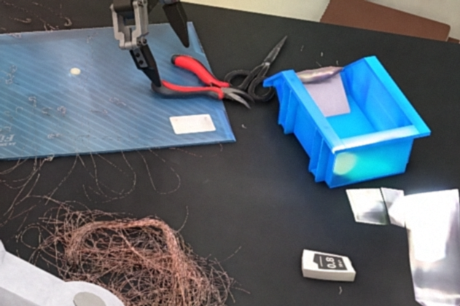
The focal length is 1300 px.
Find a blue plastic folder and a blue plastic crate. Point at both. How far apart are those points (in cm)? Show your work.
Blue plastic folder: pixel (50, 73), depth ≈ 159.3 cm
Blue plastic crate: pixel (369, 130), depth ≈ 162.3 cm
Difference in the image plane ≈ 39.6 cm
Depth difference = 162.3 - 159.3 = 3.0 cm
Total distance = √(difference in the image plane² + depth difference²) = √(39.6² + 3.0²) = 39.7 cm
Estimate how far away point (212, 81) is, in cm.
162.4
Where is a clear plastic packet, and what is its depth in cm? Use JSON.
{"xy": [442, 273], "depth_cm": 147.2}
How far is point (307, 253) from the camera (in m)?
1.439
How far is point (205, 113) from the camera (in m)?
1.597
